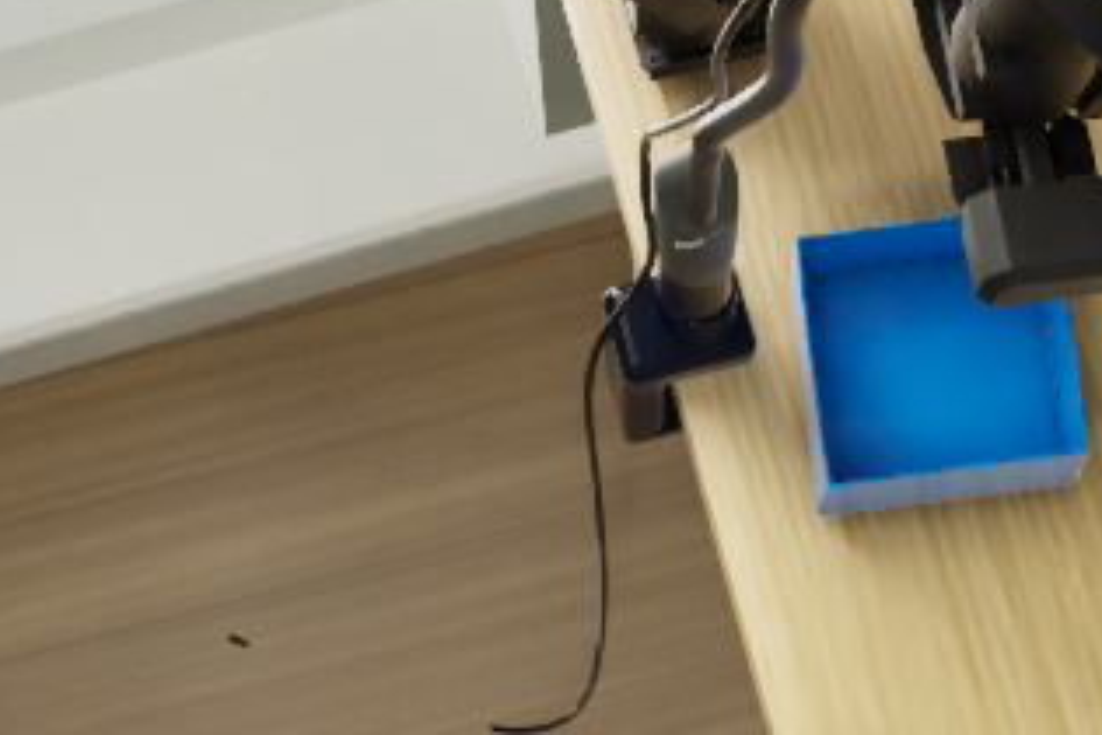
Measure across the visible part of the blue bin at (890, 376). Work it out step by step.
Real size: about 11.7 cm
Edges: (919, 220), (955, 499)
Size in the image = sqrt((955 - 919)^2 + (499 - 220)^2) = 281 px
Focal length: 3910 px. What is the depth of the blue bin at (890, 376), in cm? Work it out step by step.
Depth = focal length * real size / size in the image = 3910 * 11.7 / 281 = 162.8 cm
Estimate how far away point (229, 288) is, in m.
2.390
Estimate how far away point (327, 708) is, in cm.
234.4
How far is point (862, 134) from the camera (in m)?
1.697
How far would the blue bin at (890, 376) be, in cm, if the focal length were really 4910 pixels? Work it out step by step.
Depth = focal length * real size / size in the image = 4910 * 11.7 / 281 = 204.4 cm
